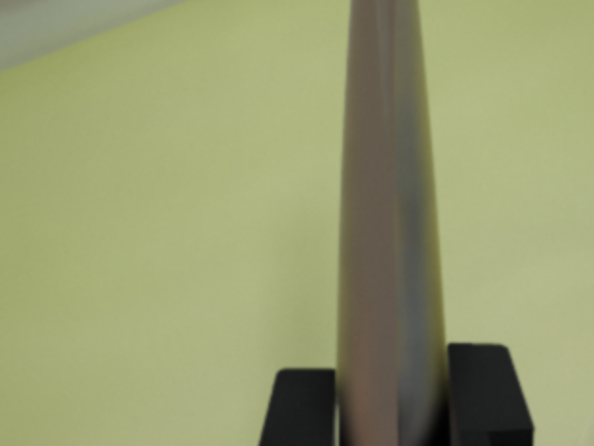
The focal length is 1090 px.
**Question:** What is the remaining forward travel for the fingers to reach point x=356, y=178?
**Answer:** Something like 1 cm.

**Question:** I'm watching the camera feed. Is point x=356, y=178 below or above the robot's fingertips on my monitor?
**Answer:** In the camera image, point x=356, y=178 is above the robot's fingertips.

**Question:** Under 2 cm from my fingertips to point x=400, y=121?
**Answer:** No.

